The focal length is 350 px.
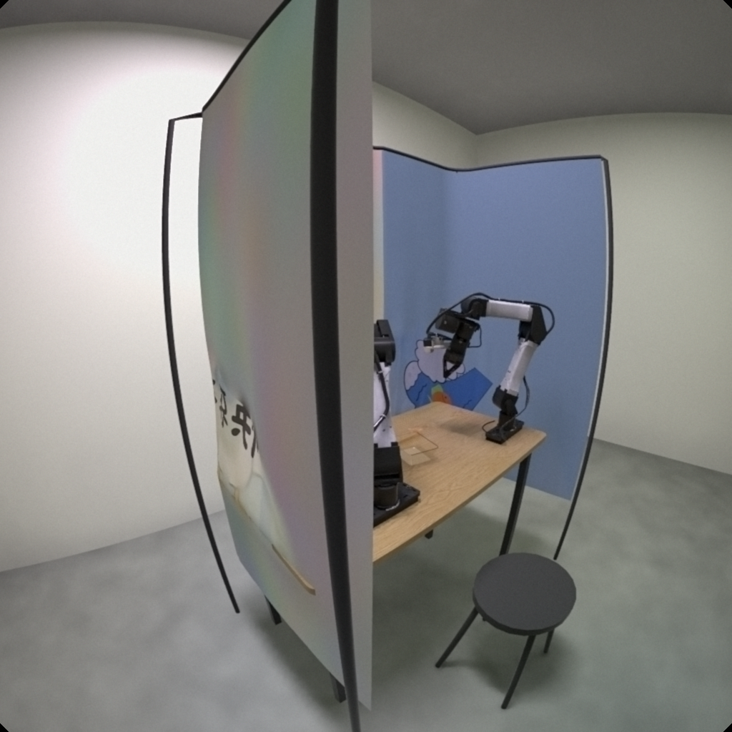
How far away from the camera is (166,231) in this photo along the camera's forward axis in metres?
0.82

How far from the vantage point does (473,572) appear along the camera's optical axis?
1403 mm

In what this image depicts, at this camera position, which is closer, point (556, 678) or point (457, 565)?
point (556, 678)

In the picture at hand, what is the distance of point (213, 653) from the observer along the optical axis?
93.9cm

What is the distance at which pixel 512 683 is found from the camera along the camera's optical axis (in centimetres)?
69.9

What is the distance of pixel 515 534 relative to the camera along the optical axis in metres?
1.63

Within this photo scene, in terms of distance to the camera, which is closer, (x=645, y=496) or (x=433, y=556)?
(x=433, y=556)

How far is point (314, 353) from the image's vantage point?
28.0 centimetres

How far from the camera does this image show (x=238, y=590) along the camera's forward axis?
128.6cm

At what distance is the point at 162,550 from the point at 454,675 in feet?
4.94

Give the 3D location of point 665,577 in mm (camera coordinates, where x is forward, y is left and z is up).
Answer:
(1057, -1472, -1037)

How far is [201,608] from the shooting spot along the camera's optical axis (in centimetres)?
114.9

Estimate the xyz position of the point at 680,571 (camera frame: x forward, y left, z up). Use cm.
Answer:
(104.9, -159.0, -103.8)

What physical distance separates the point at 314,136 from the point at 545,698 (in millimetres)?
1542

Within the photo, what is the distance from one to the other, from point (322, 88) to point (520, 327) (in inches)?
43.35

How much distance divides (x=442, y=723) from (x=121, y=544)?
1765 millimetres

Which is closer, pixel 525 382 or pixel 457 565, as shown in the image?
pixel 525 382
